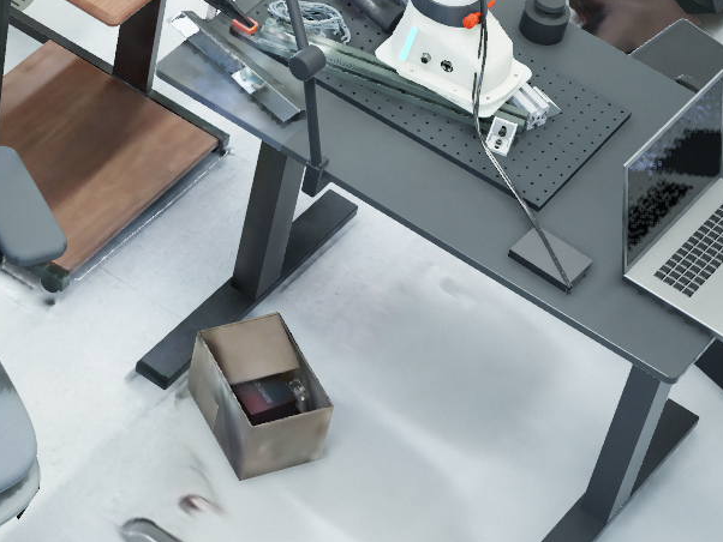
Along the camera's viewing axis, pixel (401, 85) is 4.70 meters out.
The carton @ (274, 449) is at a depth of 5.02 meters.
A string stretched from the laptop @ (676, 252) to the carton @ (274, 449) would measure 0.85 meters.
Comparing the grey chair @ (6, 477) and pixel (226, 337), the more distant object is pixel (226, 337).
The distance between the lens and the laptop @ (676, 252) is 4.58 meters.
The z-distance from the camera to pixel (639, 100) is 4.84 meters.
